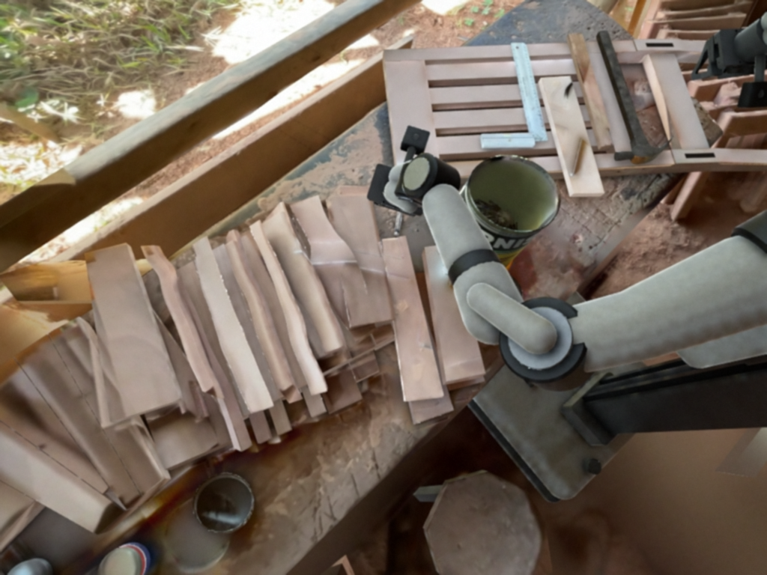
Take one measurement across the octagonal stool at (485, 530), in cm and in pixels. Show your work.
Actual span ≈ 23.7 cm
Edge pixels: (428, 546), (541, 515)
Span in pixels = √((541 - 428)² + (546 - 515)²) = 117 px
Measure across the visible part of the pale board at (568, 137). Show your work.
Actual span ≈ 7.2 cm
Edge pixels: (554, 141), (587, 132)
Span in pixels = √((587 - 554)² + (141 - 132)²) = 34 px
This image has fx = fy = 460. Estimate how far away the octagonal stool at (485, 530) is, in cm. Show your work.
Depth = focal length × actual span / span in pixels = 460 × 23.7 / 117 = 93.2 cm
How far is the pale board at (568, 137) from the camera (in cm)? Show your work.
Depth = focal length × actual span / span in pixels = 460 × 7.2 / 34 = 97.4 cm
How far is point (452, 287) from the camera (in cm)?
84.3
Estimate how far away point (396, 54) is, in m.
1.067
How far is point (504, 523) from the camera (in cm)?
92.5
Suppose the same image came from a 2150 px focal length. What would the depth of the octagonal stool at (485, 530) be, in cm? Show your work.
Depth = focal length × actual span / span in pixels = 2150 × 23.7 / 117 = 435.5 cm
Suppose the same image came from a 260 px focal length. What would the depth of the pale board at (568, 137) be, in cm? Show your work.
Depth = focal length × actual span / span in pixels = 260 × 7.2 / 34 = 55.1 cm
